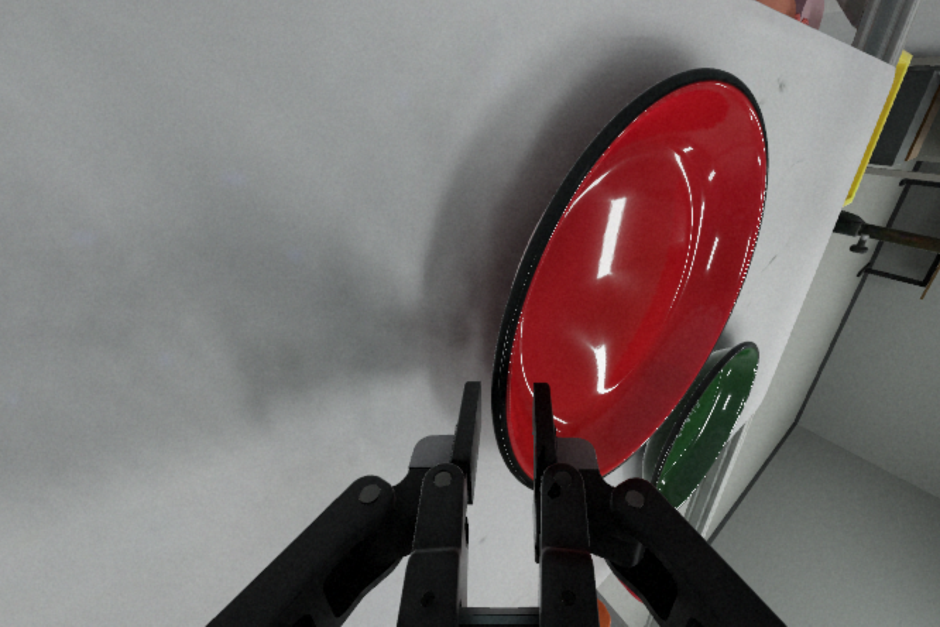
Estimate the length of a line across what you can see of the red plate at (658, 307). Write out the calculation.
Real span ≈ 22.0 cm
Edges: (526, 485), (732, 73)
Span in pixels = √((732 - 526)² + (485 - 73)²) = 461 px
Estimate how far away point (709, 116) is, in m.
0.200
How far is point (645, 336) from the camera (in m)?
0.289
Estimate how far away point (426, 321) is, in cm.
15.4
